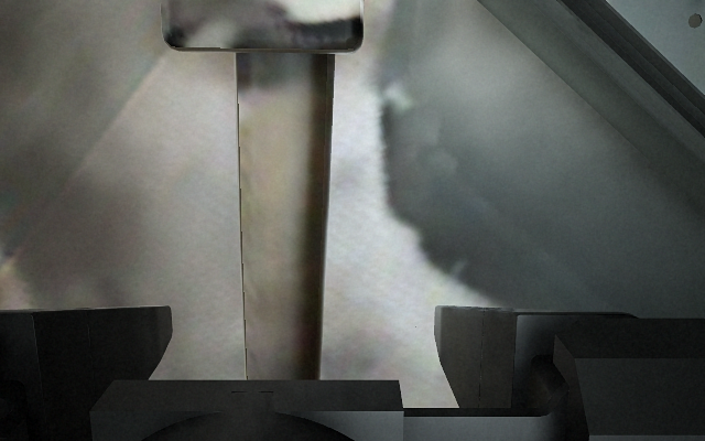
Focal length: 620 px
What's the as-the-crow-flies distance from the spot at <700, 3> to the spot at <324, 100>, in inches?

5.4 inches.

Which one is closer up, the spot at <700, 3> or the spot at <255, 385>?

The spot at <255, 385>.

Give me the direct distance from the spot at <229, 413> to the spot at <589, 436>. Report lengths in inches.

2.3 inches.

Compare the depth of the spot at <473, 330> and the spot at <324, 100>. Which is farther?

The spot at <324, 100>.

